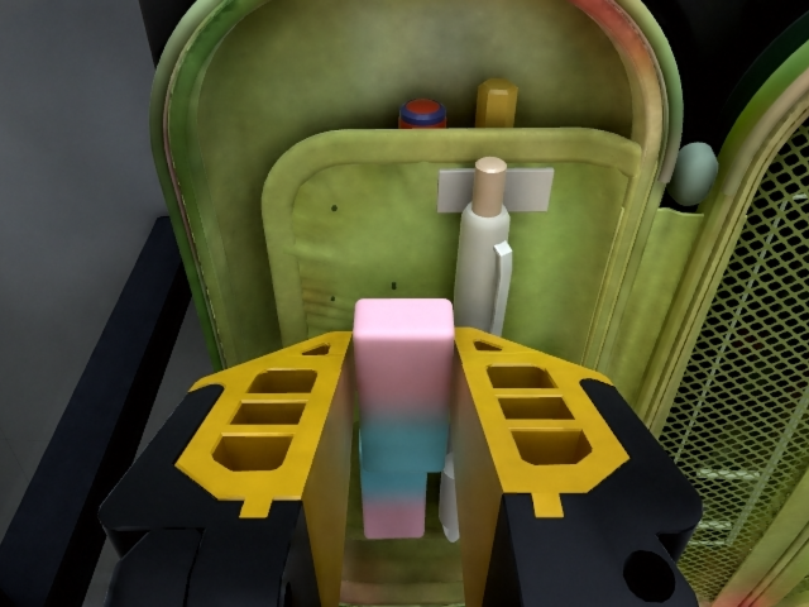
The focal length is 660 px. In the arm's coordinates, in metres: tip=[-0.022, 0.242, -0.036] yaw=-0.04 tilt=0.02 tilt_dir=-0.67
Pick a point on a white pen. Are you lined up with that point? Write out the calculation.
White pen: at (479, 263)
Spot straight below the gripper: (402, 295)
Offset right in the picture ≈ 0.017 m
Offset up in the picture ≈ 0.018 m
Picture right, in the arm's axes = (cos(yaw), sin(yaw)) = (cos(-0.04), sin(-0.04)) = (0.999, -0.040)
Picture up, in the arm's axes = (-sin(yaw), cos(yaw)) = (0.040, 0.999)
Move = offset right × picture right + offset up × picture up = 0.017 × (0.999, -0.040) + 0.018 × (0.040, 0.999) = (0.018, 0.017) m
Goal = tip + move = (-0.022, 0.242) + (0.018, 0.017) = (-0.004, 0.259) m
Distance to move = √(0.018² + 0.017²) = 0.025 m
Lined up (within 0.02 m)? 0.025 ≥ 0.02, so no
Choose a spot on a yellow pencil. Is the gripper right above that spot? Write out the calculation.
Yellow pencil: at (491, 104)
Spot straight below the gripper: (402, 295)
Offset right in the picture ≈ 0.018 m
Offset up in the picture ≈ 0.047 m
Picture right, in the arm's axes = (cos(yaw), sin(yaw)) = (cos(-0.04), sin(-0.04)) = (0.999, -0.040)
Picture up, in the arm's axes = (-sin(yaw), cos(yaw)) = (0.040, 0.999)
Move = offset right × picture right + offset up × picture up = 0.018 × (0.999, -0.040) + 0.047 × (0.040, 0.999) = (0.020, 0.046) m
Goal = tip + move = (-0.022, 0.242) + (0.020, 0.046) = (-0.002, 0.288) m
Distance to move = √(0.020² + 0.046²) = 0.050 m
Lined up (within 0.02 m)? 0.050 ≥ 0.02, so no
